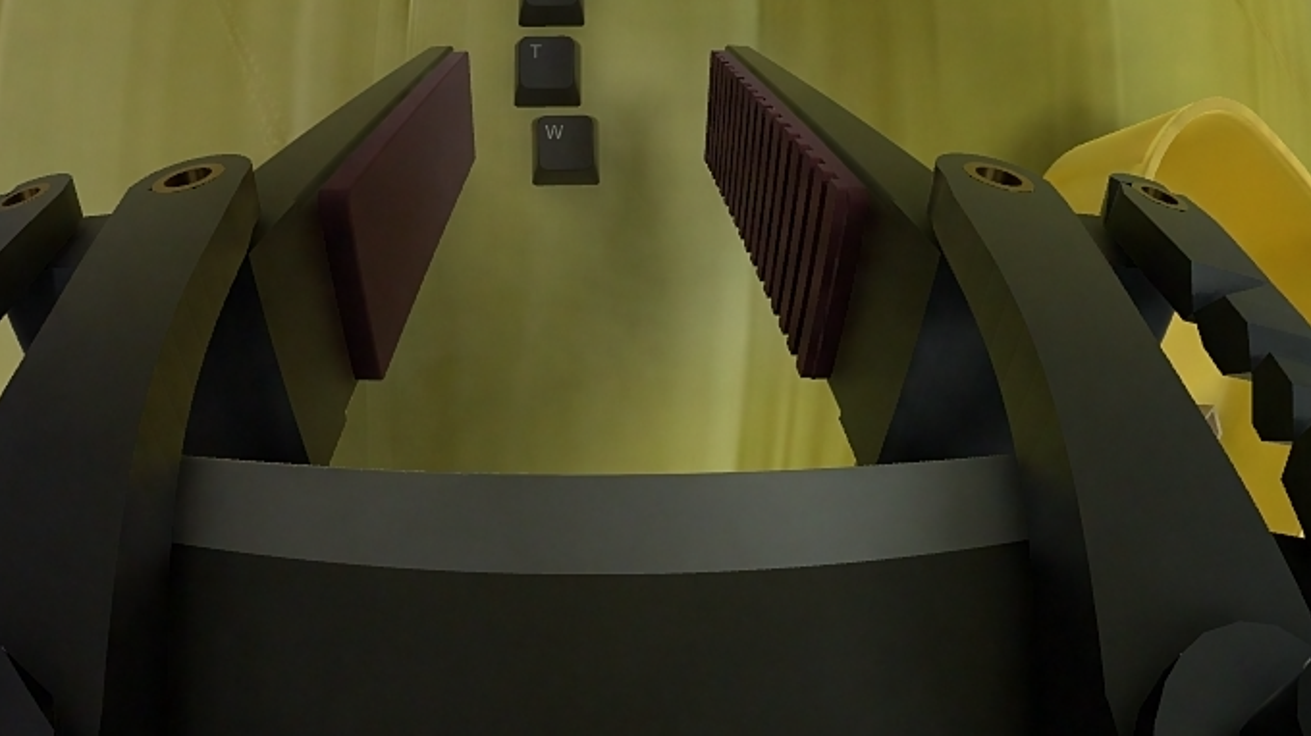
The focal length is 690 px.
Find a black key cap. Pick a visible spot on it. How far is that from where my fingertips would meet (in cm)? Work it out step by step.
Where the fingertips would meet: pixel (589, 103), depth ≈ 12.1 cm
Black key cap: pixel (558, 155), depth ≈ 16.9 cm
Ahead = object depth - fingertip depth = 16.9 - 12.1 = 4.8 cm
Right of the fingertips ≈ -0.7 cm
Down from the fingertips ≈ -0.2 cm
Straight-line distance = √(ahead² + right² + down²) = √(4.8² + (-0.7)² + (-0.2)²) = 4.9 cm
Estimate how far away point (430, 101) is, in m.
0.088
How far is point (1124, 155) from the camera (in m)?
0.130
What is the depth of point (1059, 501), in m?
0.020
